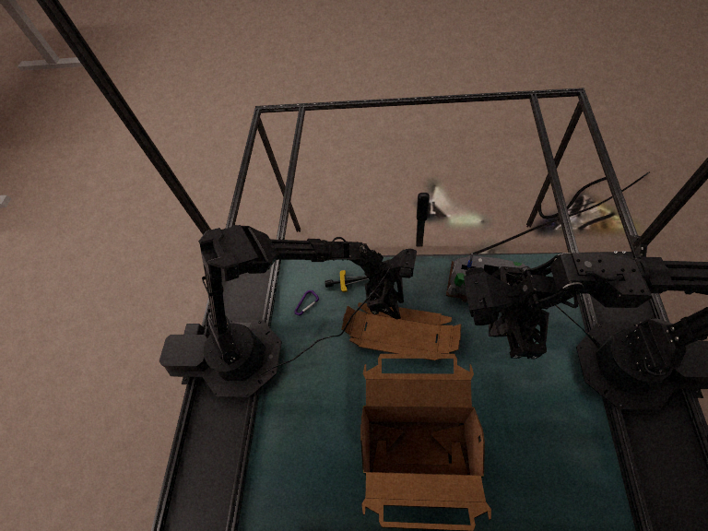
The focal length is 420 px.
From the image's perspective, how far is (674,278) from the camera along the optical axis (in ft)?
1.942

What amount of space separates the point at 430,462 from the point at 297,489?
302 millimetres

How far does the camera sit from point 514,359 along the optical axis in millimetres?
1031

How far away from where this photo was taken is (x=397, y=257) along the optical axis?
0.980 m

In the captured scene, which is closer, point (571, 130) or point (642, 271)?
point (642, 271)

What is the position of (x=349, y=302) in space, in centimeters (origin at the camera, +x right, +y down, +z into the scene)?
(-1.1, 10.3, 115.7)

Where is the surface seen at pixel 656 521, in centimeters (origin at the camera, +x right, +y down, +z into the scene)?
(60.8, 51.4, 83.8)

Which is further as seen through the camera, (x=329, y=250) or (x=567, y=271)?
(x=329, y=250)

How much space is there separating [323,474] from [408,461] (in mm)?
196

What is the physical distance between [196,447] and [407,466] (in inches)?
19.68

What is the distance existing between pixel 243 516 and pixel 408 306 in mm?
627

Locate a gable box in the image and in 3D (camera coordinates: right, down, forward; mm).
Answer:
(410, 471), at (125, 455, 922)

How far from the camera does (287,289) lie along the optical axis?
47.17 inches

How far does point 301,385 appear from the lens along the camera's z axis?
1.051m

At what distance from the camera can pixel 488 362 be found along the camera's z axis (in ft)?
3.393

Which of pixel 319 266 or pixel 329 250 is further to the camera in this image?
pixel 319 266

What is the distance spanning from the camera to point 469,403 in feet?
2.719

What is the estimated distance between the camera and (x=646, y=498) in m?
0.860
